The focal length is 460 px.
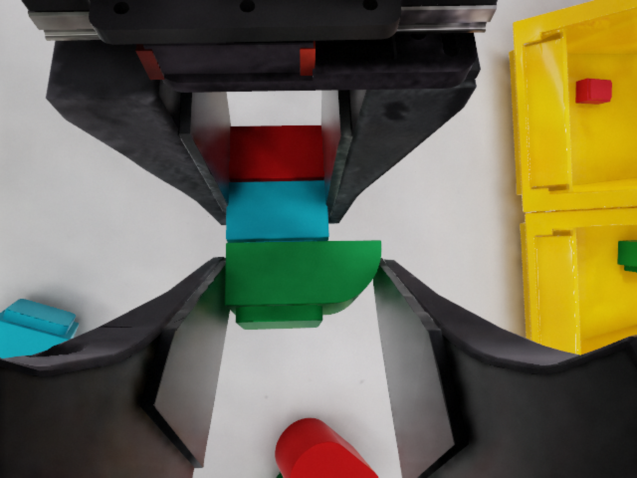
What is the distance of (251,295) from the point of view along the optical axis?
0.442 ft

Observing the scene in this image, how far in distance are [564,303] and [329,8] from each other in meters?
0.28

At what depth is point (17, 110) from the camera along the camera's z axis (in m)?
0.22

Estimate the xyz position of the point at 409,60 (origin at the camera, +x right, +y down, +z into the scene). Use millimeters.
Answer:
(17, -33, 85)

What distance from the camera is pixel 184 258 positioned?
0.829ft

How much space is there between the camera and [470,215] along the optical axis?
0.32 metres

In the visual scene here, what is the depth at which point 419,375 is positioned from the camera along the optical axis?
0.10m

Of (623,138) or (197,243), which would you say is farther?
(623,138)

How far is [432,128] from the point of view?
10.3 cm

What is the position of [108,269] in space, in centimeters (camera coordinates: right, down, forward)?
(-11.0, 1.6, 24.0)

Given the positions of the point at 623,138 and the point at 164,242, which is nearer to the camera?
the point at 164,242

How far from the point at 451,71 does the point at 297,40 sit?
0.097 feet

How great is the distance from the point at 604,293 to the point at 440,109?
0.34 m

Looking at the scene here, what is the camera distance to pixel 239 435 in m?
0.27

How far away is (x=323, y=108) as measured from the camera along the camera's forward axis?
0.14 m

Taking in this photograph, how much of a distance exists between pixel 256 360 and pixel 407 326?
7.10 inches

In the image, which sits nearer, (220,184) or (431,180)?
(220,184)
